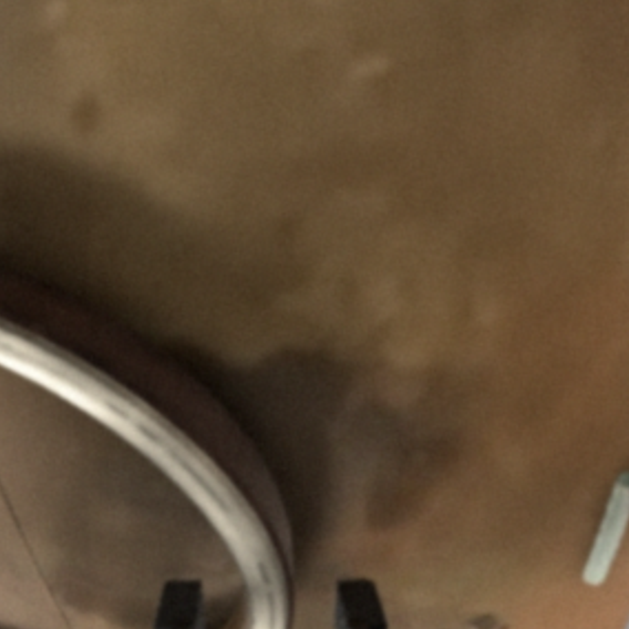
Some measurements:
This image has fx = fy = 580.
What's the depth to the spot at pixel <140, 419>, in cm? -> Looks like 10.1 centimeters.
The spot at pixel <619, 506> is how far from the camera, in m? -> The depth is 0.147 meters.
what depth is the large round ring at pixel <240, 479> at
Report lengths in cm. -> The large round ring at pixel <240, 479> sits about 11.1 centimeters away.
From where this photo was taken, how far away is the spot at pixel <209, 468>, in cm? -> Maybe 10.6 centimeters.
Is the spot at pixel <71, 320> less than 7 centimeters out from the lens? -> nope
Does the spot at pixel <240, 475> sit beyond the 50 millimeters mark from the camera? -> yep
